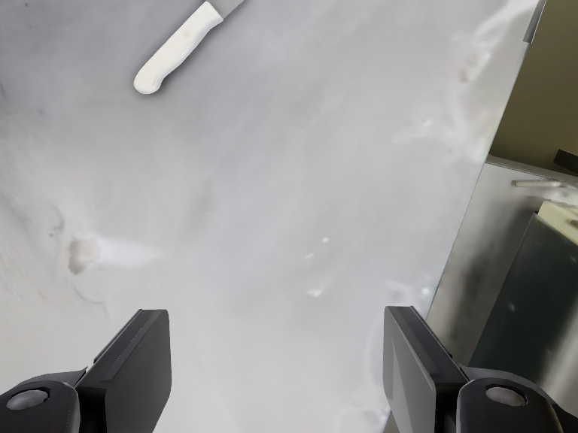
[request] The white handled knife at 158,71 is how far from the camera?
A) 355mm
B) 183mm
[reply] A
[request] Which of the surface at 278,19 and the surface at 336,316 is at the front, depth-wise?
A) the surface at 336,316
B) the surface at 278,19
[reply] B
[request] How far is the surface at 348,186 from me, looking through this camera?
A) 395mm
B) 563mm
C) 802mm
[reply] A
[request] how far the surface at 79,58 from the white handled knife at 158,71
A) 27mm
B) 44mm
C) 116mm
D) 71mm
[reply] D
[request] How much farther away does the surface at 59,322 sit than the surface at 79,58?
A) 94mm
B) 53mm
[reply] A
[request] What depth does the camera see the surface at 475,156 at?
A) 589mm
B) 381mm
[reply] B
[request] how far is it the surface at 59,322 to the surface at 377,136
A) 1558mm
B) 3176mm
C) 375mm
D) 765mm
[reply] C
